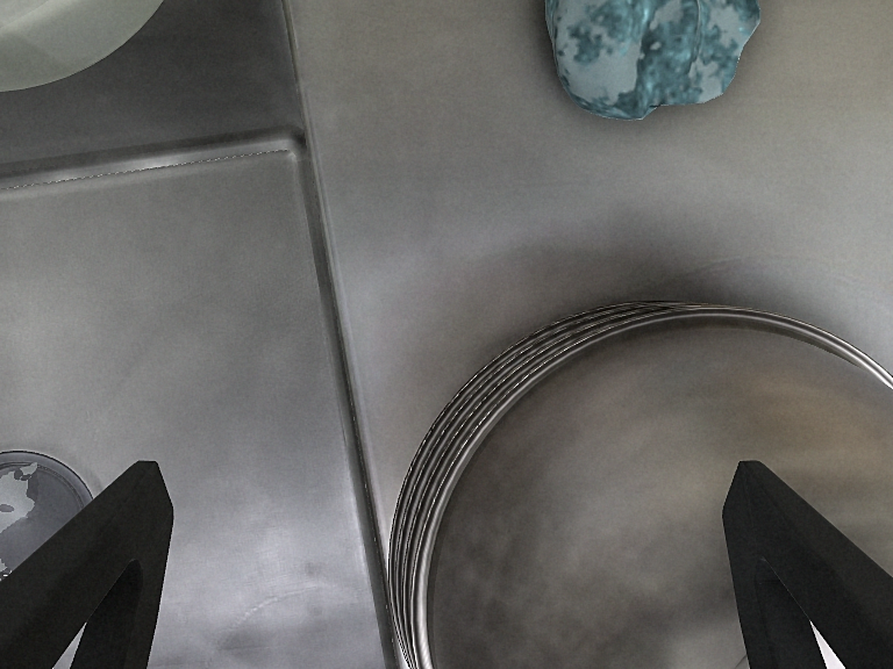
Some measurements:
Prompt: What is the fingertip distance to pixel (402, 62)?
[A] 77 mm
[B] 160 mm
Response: B

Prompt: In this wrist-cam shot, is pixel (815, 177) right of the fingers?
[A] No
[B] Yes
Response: B

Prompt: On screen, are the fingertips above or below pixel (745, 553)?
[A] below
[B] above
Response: B

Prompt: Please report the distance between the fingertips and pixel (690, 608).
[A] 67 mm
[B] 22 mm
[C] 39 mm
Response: A

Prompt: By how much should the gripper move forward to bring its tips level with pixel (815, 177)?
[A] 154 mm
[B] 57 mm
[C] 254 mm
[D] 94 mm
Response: A

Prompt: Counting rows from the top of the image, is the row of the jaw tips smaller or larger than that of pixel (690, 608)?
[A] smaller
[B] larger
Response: A

